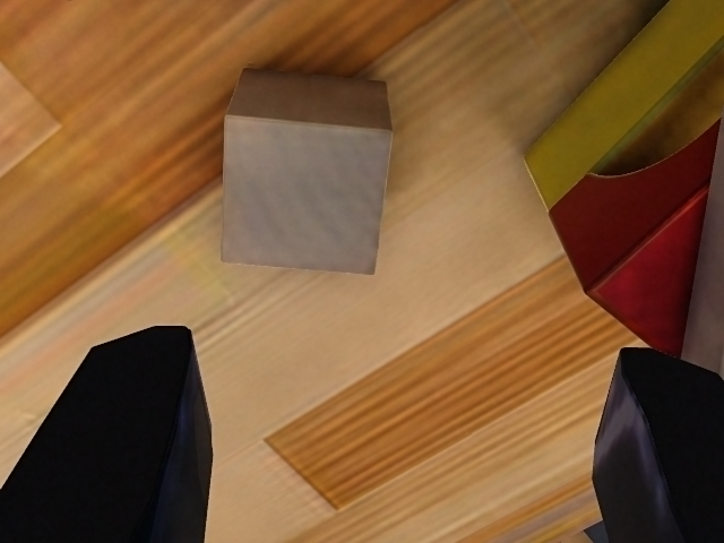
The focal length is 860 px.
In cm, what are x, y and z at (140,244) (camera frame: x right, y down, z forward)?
(-5.0, -0.6, 19.3)

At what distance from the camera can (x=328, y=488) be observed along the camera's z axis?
23.0 cm

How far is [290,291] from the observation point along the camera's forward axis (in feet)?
0.656

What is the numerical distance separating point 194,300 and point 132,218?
2.4 cm

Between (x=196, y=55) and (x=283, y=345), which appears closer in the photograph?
(x=196, y=55)

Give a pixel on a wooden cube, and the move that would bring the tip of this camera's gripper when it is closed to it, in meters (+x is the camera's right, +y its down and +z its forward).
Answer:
[281, 136], offset (-0.020, -0.039, 0.039)

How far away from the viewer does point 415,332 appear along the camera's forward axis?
206 millimetres

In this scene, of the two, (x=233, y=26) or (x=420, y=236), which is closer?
(x=233, y=26)

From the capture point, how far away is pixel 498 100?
0.585 ft

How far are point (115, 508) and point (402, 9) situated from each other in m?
0.120

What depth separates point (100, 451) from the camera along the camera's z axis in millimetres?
86

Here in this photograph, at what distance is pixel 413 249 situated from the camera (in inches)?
7.67

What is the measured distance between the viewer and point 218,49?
6.78 inches

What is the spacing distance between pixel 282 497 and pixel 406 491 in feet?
0.110

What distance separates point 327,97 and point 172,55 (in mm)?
35

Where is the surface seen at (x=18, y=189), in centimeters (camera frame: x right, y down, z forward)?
(-7.4, -1.8, 18.6)

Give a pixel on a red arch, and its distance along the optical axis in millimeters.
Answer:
[611, 249], 133 millimeters

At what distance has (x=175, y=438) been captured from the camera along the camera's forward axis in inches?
3.50

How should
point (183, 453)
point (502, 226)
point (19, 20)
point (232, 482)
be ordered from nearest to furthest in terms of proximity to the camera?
point (183, 453), point (19, 20), point (502, 226), point (232, 482)
